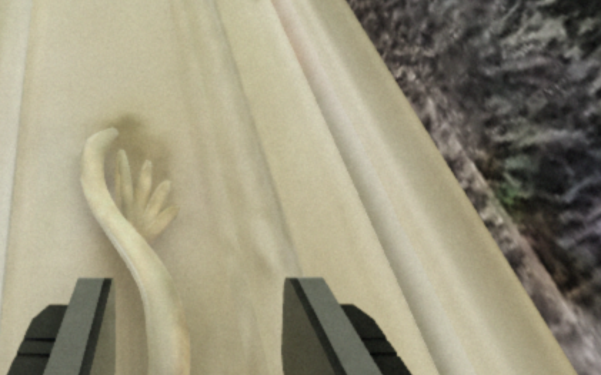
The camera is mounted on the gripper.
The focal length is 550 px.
1. Given the spot at pixel column 112, row 157 and the spot at pixel column 560, row 335, return the one farther from the camera. Reply in plain English.
Probably the spot at pixel column 560, row 335.
2. Estimate the true distance between the spot at pixel column 169, row 100 and the spot at pixel column 93, row 97. Roughly is fine. Reply in plain English.
About 0.03 meters.
3. Looking at this photo, what's the depth of the spot at pixel column 406, row 361? Roughly is fine. Reply in plain English.
Somewhere near 0.20 meters.
4. What is the true 3D distance from the spot at pixel column 112, row 157 to the spot at pixel column 523, row 14? Roughly is fine. Reply in plain English.
I get 0.20 meters.
5. Which sits closer to the camera, the spot at pixel column 169, row 100 or the spot at pixel column 523, row 14, in this frame? Reply in plain English.
Closer: the spot at pixel column 169, row 100
